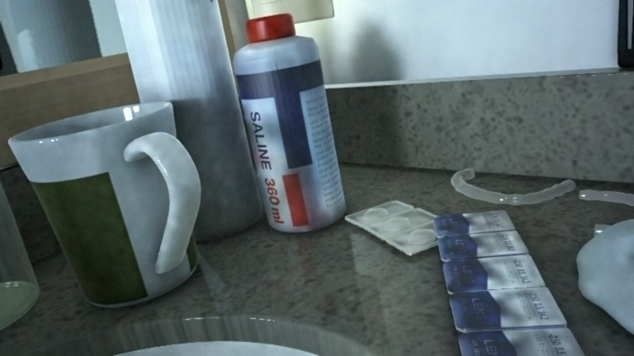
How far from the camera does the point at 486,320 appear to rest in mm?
225

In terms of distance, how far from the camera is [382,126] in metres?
0.470

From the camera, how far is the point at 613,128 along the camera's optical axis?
0.343m

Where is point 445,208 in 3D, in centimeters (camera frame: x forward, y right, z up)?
(37.1, 9.4, -2.2)

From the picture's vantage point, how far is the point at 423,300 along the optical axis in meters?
0.264

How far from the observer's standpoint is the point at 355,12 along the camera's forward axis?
18.55 inches

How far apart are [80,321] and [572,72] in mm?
365

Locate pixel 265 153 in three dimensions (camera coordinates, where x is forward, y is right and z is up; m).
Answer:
(0.359, -0.036, 0.017)

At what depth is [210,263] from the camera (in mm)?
351

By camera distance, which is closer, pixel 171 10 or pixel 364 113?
pixel 171 10

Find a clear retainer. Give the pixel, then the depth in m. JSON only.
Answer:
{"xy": [457, 185], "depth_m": 0.389}

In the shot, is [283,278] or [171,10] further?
[171,10]

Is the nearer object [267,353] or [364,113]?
[267,353]

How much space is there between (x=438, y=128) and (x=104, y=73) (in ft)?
0.952

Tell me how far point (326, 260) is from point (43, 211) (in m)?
0.243

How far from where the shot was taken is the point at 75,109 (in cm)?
42.0

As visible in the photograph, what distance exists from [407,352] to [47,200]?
21.5 cm

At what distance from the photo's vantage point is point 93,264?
0.985 feet
